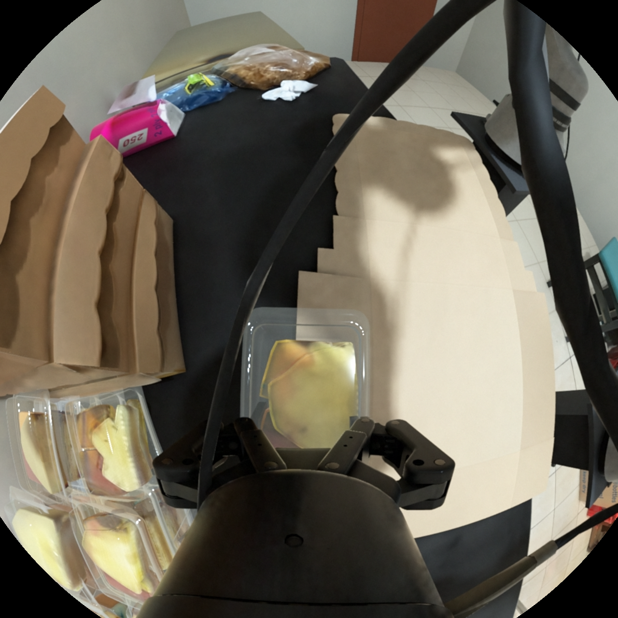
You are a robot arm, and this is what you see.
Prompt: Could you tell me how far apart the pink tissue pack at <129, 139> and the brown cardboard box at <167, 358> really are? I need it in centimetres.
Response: approximately 42.0 cm

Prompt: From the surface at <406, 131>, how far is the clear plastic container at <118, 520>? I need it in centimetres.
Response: approximately 63.1 cm

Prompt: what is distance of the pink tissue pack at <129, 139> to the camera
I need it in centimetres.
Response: approximately 31.8 cm

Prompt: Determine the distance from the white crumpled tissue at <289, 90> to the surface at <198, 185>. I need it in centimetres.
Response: approximately 29.0 cm

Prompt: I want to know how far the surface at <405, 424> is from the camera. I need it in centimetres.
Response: approximately 13.5 cm

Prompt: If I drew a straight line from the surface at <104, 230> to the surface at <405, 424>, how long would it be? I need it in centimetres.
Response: approximately 25.8 cm

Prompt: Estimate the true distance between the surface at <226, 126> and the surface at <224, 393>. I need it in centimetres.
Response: approximately 46.4 cm

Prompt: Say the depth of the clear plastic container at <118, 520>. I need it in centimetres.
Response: approximately 11.4 cm

